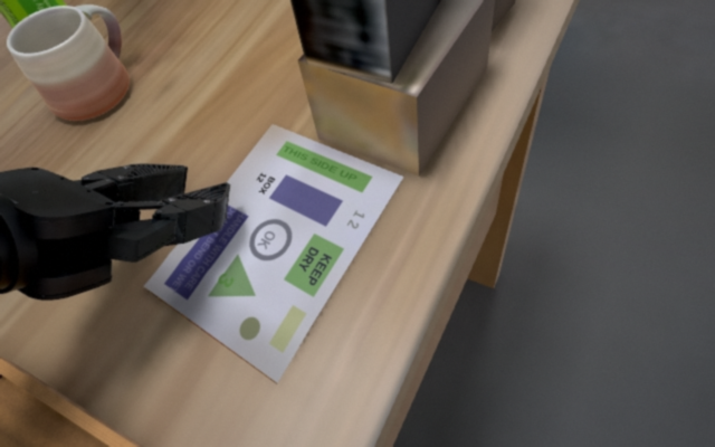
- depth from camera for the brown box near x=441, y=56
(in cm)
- It's about 38.8cm away.
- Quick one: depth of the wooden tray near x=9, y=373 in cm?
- Estimated at 36.0cm.
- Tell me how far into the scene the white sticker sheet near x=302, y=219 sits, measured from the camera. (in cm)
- It's roughly 43.0cm from the lens.
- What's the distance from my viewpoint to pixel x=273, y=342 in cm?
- I'd estimate 37.5cm.
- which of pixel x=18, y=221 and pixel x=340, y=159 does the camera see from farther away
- Pixel x=340, y=159 is the farther one.
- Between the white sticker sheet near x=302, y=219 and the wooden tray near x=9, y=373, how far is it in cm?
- Just about 23.6cm.
